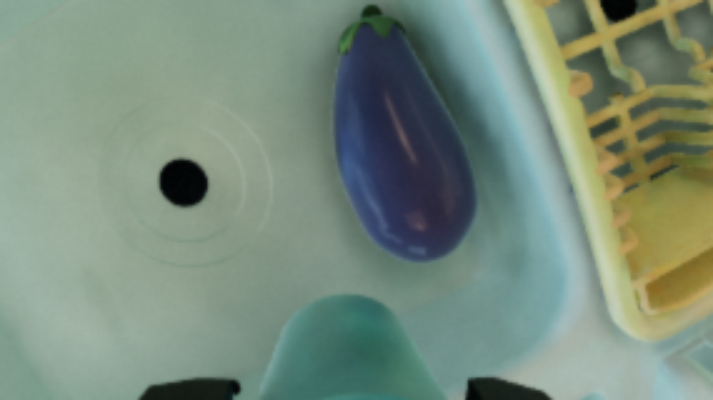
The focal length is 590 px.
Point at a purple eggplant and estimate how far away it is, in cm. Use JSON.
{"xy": [396, 193], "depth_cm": 16.5}
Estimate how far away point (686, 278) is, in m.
0.155
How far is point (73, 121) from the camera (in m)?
0.204
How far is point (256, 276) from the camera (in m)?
0.216
